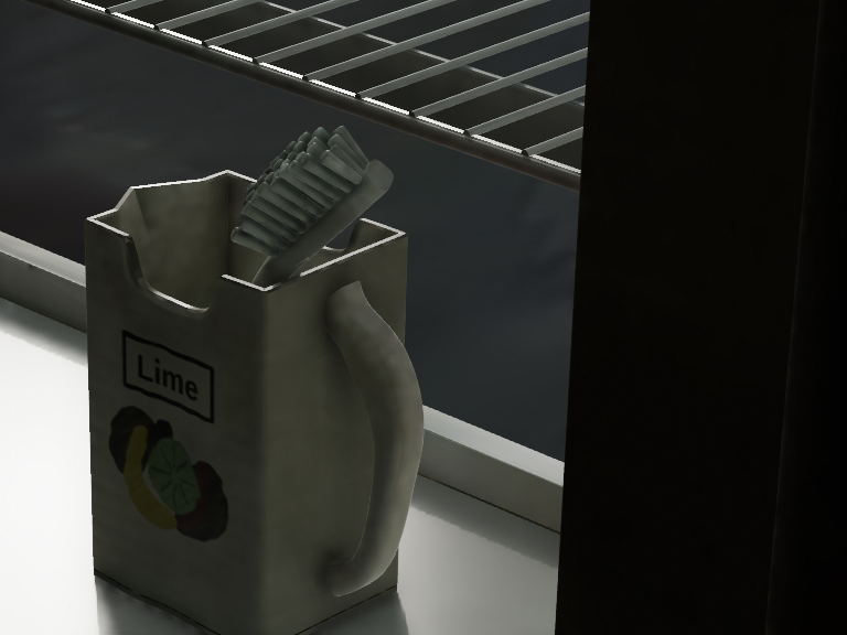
Operator: Is the breadth of the brush smaller than 0.03 m?
Robot: Nope
Operator: Please report the distance between the lens and the brush. (in m) Reply in plain English.
Robot: It's roughly 1.32 m from the lens.
Operator: Roughly how far is the brush at 281,228 from the container at 267,513 in the actual scene? (in m) Reply in plain English.
Robot: Approximately 0.13 m.
Operator: Distance of the container at 267,513 from the lens? (in m) Reply in plain English.
Robot: 1.37 m, roughly.
